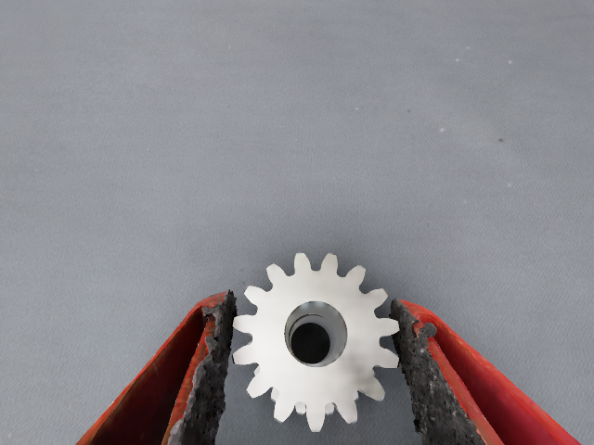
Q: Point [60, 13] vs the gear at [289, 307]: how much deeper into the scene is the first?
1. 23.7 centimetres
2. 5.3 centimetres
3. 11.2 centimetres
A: 3
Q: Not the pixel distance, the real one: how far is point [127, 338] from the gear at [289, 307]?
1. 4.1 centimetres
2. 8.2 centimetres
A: 2
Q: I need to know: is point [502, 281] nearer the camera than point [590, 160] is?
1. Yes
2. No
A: 1
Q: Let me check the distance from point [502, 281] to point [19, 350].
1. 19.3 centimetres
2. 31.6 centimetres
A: 1
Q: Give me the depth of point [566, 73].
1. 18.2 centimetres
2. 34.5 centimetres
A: 1
